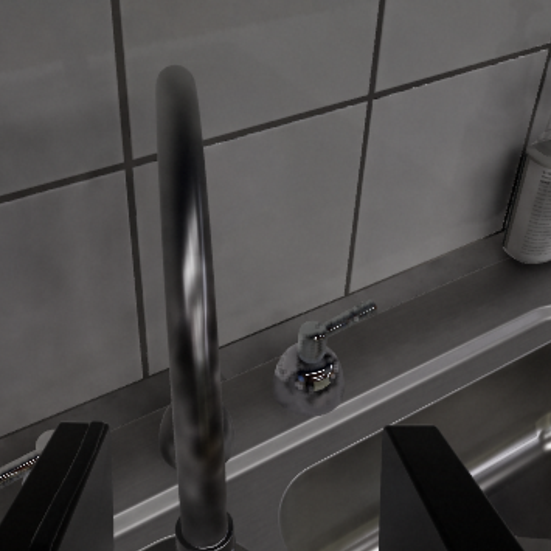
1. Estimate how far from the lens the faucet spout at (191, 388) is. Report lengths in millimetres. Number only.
247
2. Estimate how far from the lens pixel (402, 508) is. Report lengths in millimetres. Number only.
96
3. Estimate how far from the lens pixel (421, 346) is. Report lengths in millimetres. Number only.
659
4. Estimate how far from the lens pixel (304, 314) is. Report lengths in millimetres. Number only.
692
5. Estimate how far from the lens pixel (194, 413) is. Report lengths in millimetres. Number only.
249
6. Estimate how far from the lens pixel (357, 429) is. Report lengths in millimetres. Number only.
599
